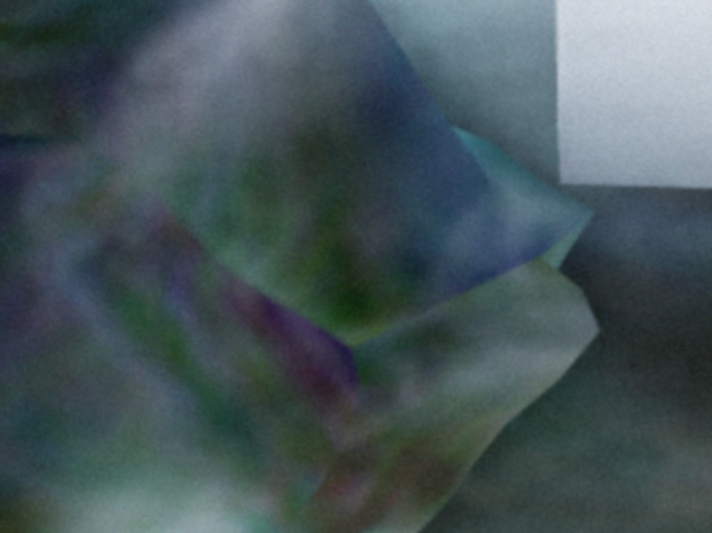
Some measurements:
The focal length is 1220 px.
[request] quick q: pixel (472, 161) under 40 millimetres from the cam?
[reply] No.
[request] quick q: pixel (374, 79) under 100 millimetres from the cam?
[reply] Yes.
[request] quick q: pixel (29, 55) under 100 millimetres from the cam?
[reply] Yes.
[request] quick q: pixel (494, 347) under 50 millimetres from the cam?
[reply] No.
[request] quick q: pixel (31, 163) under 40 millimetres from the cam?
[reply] No.
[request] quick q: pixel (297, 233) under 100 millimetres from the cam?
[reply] Yes.
